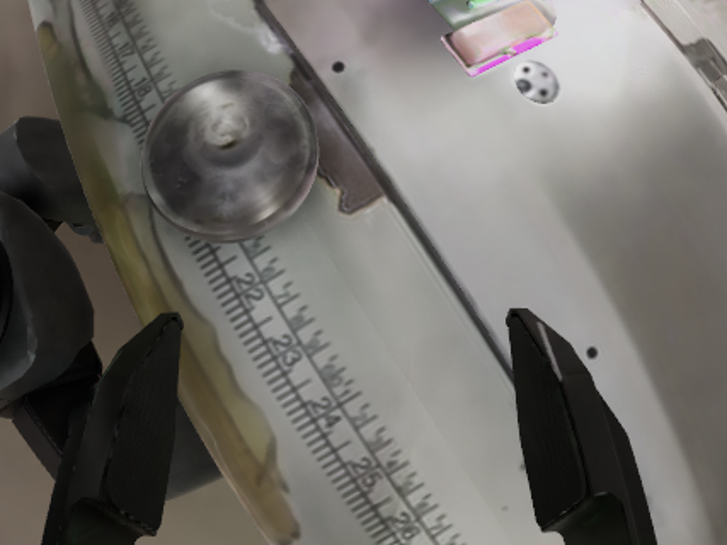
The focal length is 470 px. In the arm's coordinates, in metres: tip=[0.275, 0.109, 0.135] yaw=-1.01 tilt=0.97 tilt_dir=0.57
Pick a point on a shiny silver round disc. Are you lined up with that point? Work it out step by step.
Shiny silver round disc: pixel (246, 143)
Where the gripper would land if it went straight down: (348, 328)
Gap right in the image ≈ -0.035 m
Gap up in the image ≈ 0.061 m
Image right, in the arm's axes = (cos(yaw), sin(yaw)) = (cos(-1.01), sin(-1.01)) = (0.532, -0.847)
Image up, in the arm's axes = (-sin(yaw), cos(yaw)) = (0.847, 0.532)
Move = gap right × image right + gap up × image up = -0.035 × (0.532, -0.847) + 0.061 × (0.847, 0.532) = (0.033, 0.062) m
Goal = tip + move = (0.275, 0.109) + (0.033, 0.062) = (0.308, 0.171) m
Distance to move = √(0.033² + 0.062²) = 0.070 m
Lined up (within 0.02 m)? 0.070 ≥ 0.02, so no
